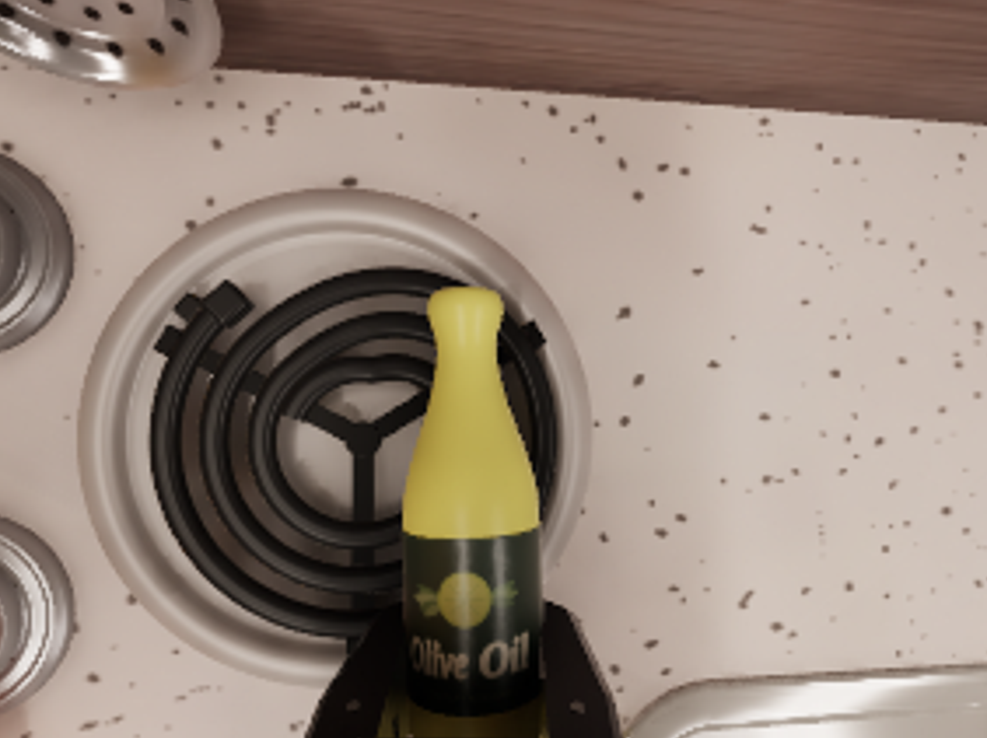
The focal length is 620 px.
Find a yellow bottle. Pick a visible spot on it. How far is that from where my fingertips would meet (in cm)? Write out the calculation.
Where the fingertips would meet: at (477, 637), depth ≈ 16.0 cm
Yellow bottle: at (484, 536), depth ≈ 13.2 cm
Ahead = object depth − fingertip depth = 13.2 − 16.0 = -2.8 cm
Right of the fingertips ≈ 0.3 cm
Down from the fingertips ≈ -3.1 cm
Total distance = √(ahead² + right² + down²) = √((-2.8)² + 0.3² + (-3.1)²) = 4.2 cm
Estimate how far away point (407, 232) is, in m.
0.17
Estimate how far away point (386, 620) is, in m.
0.14
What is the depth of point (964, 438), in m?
0.20
